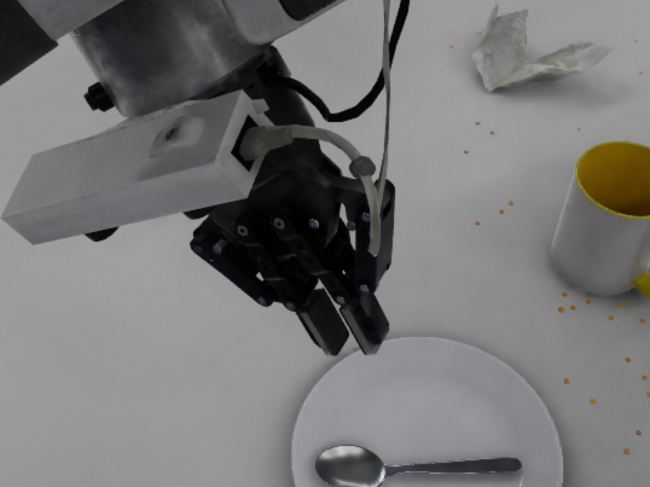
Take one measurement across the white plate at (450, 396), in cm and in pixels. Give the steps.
Physical span ≈ 18.8 cm
Opposite edges: (291, 462), (562, 462)
Span in pixels = 562 - 291 = 271 px
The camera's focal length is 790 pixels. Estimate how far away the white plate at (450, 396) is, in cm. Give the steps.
Distance from the camera = focal length * physical span / span in pixels = 790 * 18.8 / 271 = 54.8 cm
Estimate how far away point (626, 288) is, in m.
0.65
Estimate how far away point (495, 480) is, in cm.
55.6
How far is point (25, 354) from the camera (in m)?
0.61
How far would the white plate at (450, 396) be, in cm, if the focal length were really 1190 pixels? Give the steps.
Distance from the camera = focal length * physical span / span in pixels = 1190 * 18.8 / 271 = 82.6 cm
